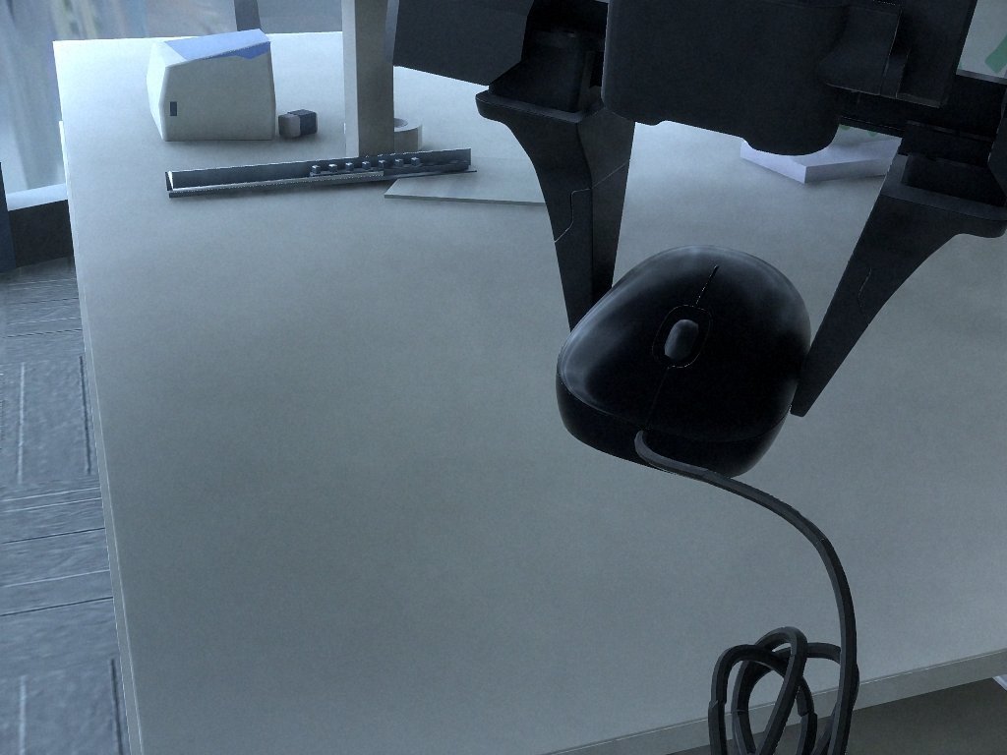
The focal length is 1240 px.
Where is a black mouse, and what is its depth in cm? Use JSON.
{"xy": [640, 358], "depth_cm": 30.3}
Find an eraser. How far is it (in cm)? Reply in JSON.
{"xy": [303, 122], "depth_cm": 96.7}
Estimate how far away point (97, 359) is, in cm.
57.4
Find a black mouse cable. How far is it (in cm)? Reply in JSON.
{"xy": [753, 657], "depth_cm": 26.0}
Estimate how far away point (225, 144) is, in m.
0.944
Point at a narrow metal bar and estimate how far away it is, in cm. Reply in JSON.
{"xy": [281, 177], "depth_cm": 84.2}
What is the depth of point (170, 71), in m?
0.923
